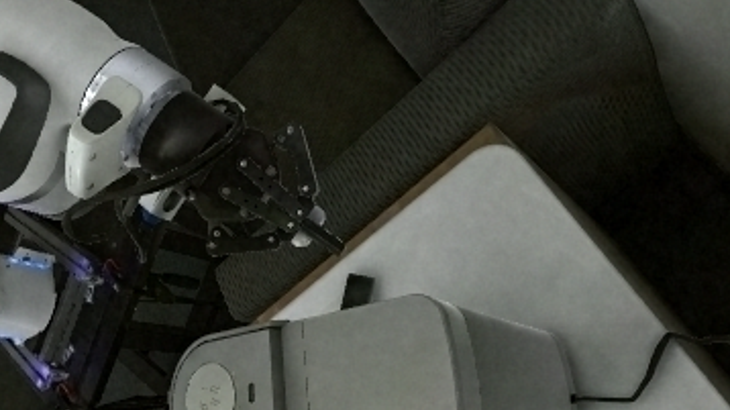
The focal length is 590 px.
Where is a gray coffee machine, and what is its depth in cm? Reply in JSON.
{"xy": [335, 382], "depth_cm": 44.8}
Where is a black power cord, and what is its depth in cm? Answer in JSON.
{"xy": [714, 339], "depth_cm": 55.8}
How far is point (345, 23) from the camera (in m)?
1.25
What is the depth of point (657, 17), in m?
0.70
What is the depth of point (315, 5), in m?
1.33
